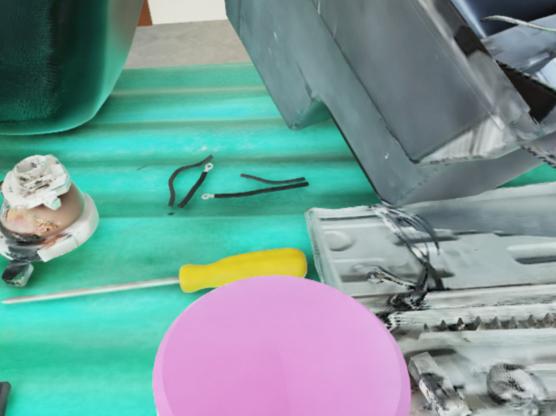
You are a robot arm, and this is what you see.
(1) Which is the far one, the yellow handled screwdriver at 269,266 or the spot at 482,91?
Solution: the yellow handled screwdriver at 269,266
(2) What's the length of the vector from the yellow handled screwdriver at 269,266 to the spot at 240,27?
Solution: 32.8 centimetres
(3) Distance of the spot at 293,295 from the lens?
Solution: 18.1 centimetres
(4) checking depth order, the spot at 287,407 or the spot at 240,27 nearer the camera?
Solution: the spot at 287,407
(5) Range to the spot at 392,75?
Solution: 24.5 centimetres
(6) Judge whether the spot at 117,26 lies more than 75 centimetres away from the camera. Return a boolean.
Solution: false
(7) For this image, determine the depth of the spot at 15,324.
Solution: 34.1 centimetres
